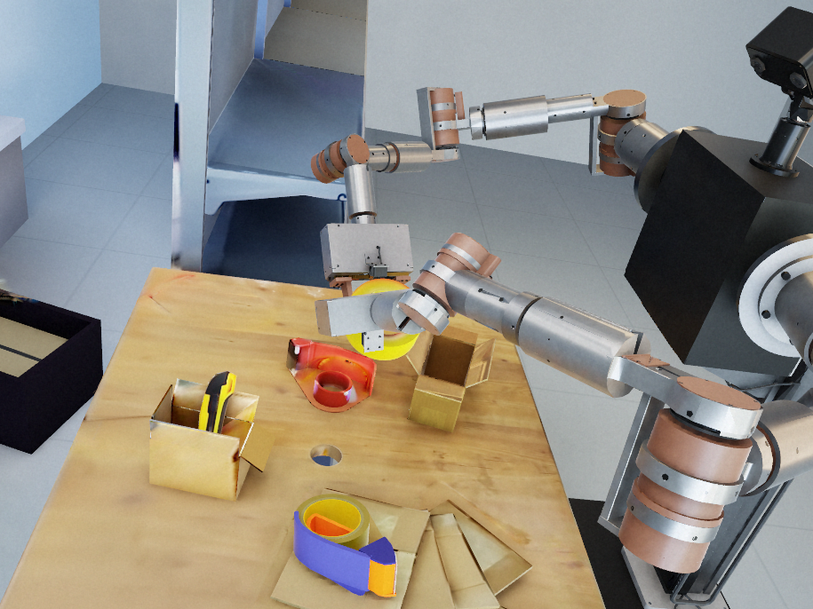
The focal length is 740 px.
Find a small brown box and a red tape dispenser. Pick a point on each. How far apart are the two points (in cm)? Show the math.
Small brown box: at (171, 433), depth ≈ 101.4 cm
Red tape dispenser: at (344, 375), depth ≈ 131.8 cm
Difference in the image plane ≈ 23.0 cm
Depth difference = 131.8 - 101.4 = 30.4 cm
Straight-line distance = √(difference in the image plane² + depth difference²) = √(23.0² + 30.4²) = 38.1 cm
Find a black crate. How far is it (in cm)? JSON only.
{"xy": [21, 408], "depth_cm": 205.0}
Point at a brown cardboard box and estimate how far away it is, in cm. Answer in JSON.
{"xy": [455, 372], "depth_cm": 139.4}
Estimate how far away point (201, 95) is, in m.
1.406
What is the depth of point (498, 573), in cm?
101.6
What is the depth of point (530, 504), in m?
1.175
